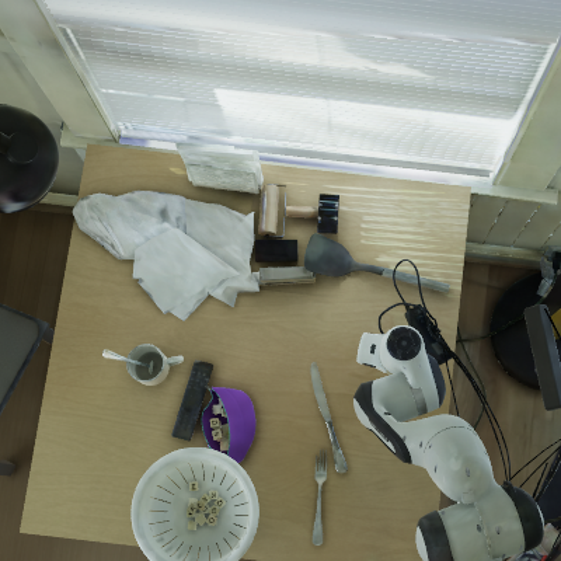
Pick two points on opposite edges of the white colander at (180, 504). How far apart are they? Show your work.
Real span ≈ 25.9 cm
Edges: (132, 504), (258, 504)
Span in the image = 258 − 132 = 126 px
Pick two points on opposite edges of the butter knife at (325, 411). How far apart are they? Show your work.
Real span ≈ 25.6 cm
Edges: (312, 363), (343, 474)
Span in the image = √((343 − 312)² + (474 − 363)²) = 115 px
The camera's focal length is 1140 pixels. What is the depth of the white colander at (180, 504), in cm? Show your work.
Distance = focal length × real span ÷ span in the image = 1140 × 25.9 ÷ 126 = 234.3 cm
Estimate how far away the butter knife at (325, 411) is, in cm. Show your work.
Distance = focal length × real span ÷ span in the image = 1140 × 25.6 ÷ 115 = 253.8 cm
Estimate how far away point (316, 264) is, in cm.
259.2
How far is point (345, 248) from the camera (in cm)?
262.6
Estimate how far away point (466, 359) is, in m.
3.353
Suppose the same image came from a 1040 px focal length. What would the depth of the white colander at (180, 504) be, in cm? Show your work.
Distance = focal length × real span ÷ span in the image = 1040 × 25.9 ÷ 126 = 213.8 cm
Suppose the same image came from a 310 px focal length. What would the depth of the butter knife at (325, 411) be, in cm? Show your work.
Distance = focal length × real span ÷ span in the image = 310 × 25.6 ÷ 115 = 69.0 cm
